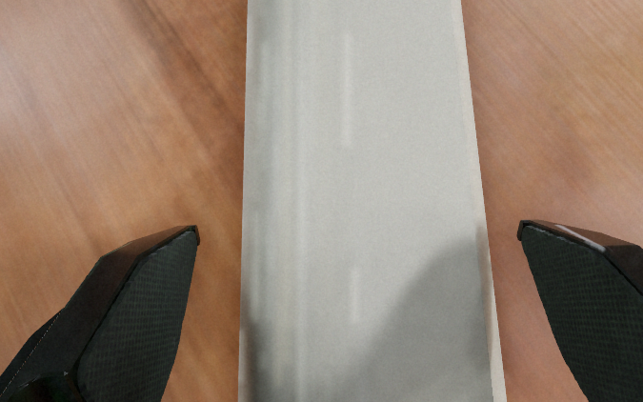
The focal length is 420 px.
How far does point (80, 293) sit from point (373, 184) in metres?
0.059

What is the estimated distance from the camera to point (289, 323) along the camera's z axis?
0.273ft

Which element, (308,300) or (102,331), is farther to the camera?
(308,300)

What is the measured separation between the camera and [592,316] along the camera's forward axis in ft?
0.249

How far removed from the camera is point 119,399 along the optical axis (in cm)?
6.6

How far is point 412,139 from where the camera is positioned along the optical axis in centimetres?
9.9

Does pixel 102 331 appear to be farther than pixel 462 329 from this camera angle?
No

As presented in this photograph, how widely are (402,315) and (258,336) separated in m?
0.030

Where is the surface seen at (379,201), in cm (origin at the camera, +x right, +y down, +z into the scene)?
(1.3, 0.0, 9.2)

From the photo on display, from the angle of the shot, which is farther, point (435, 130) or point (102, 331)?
point (435, 130)

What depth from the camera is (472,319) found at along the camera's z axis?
0.093 metres

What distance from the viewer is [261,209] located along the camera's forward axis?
0.303 ft

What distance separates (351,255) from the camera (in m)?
0.087

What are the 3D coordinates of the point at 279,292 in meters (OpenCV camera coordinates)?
(-0.009, 0.019, 0.085)

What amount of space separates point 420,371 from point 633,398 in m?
0.036

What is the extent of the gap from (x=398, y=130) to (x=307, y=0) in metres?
0.038

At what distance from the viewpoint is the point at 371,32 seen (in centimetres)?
10.2

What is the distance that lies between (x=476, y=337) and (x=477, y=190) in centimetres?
4.0

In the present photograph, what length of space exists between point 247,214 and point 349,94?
37mm

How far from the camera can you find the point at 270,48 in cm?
10.0

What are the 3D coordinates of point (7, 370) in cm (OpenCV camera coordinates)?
(-4.7, 2.6, 6.4)
